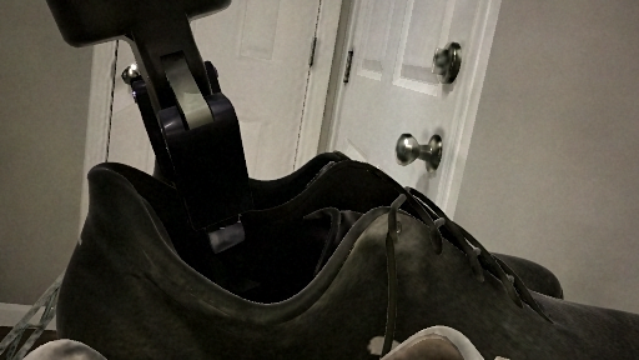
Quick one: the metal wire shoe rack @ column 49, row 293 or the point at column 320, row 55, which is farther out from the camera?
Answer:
Ranking the point at column 320, row 55 and the metal wire shoe rack @ column 49, row 293 by depth, the farther comes out as the point at column 320, row 55.
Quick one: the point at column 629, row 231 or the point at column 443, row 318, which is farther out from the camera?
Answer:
Ranking the point at column 443, row 318 and the point at column 629, row 231 by depth, the farther comes out as the point at column 629, row 231.
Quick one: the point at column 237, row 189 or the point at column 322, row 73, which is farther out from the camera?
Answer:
Ranking the point at column 322, row 73 and the point at column 237, row 189 by depth, the farther comes out as the point at column 322, row 73.
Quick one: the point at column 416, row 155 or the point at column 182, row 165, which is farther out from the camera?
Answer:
Ranking the point at column 182, row 165 and the point at column 416, row 155 by depth, the farther comes out as the point at column 416, row 155.
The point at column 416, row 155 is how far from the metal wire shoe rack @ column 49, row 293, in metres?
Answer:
The metal wire shoe rack @ column 49, row 293 and the point at column 416, row 155 are 0.633 m apart.
